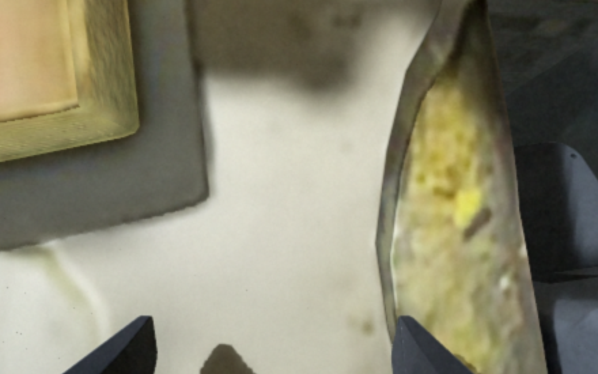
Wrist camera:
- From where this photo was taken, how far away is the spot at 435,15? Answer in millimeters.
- approx. 146 mm
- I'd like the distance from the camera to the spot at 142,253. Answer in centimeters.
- approx. 13.5 cm
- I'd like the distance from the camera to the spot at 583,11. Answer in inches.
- approx. 19.0 in
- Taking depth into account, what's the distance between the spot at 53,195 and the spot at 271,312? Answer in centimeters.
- approx. 7.1 cm
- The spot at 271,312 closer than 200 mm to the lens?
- yes
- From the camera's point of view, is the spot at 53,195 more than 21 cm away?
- no
